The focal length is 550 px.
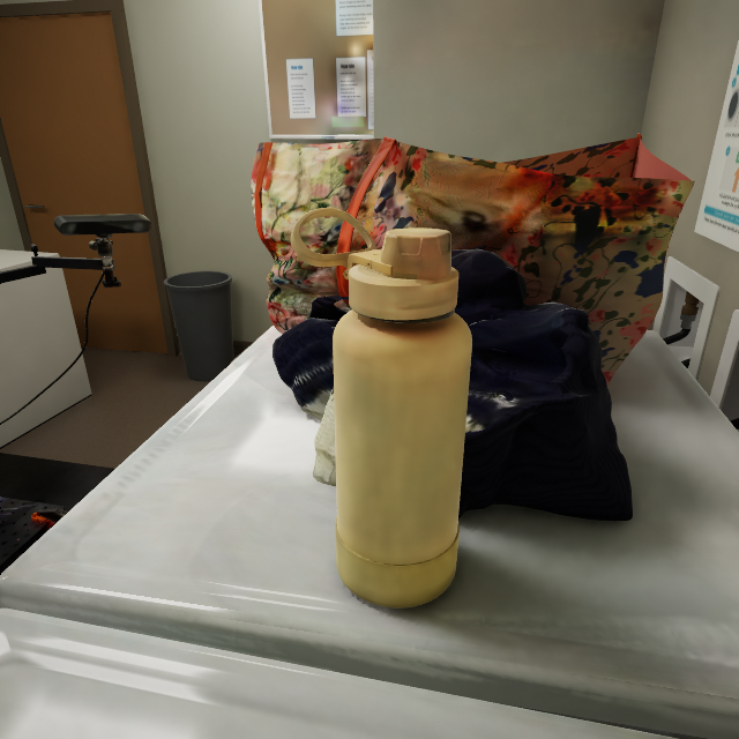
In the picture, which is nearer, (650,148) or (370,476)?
(370,476)

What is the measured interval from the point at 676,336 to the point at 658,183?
0.75 meters

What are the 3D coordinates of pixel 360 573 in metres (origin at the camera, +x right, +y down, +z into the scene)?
(-0.006, 0.143, 0.384)

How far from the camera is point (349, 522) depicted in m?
0.38

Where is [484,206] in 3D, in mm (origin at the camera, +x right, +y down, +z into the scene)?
(133, -189, 632)

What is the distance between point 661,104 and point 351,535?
1.44 metres

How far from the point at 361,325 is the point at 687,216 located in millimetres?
1095

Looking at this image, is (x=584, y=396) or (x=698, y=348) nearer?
(x=584, y=396)

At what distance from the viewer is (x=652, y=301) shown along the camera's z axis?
62.7cm

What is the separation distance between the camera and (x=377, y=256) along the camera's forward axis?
0.34 m

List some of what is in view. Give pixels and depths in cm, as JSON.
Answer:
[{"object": "pale yellow bottle", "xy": [393, 396], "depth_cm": 32.4}, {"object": "dark navy clothing", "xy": [512, 426], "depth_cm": 43.2}]

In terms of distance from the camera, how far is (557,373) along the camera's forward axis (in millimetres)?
458

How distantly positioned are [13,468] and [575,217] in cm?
126.1

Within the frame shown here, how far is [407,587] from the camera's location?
37.8 cm

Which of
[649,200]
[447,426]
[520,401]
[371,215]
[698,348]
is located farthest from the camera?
[698,348]

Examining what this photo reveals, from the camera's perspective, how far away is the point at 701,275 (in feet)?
3.48

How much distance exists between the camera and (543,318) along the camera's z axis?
1.651 feet

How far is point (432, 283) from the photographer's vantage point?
12.31 inches
